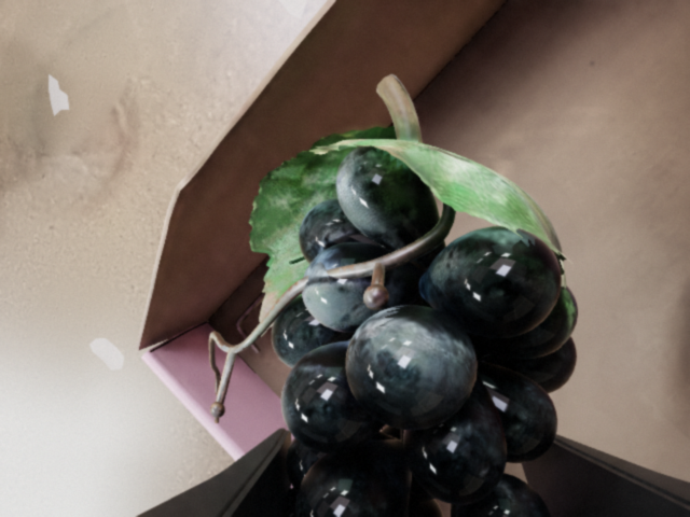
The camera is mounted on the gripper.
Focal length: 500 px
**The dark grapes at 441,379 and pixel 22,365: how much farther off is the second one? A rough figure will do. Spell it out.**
Twenty centimetres.

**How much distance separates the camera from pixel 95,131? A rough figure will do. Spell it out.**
Twenty-four centimetres.

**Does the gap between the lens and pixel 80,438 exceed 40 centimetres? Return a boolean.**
False

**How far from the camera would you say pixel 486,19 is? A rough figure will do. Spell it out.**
Twenty centimetres.

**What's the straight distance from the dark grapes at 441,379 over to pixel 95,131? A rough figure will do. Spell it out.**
Twenty-four centimetres.

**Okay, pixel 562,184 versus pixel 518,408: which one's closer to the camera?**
Pixel 518,408.

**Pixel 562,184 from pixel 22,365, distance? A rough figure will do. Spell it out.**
Twenty-eight centimetres.

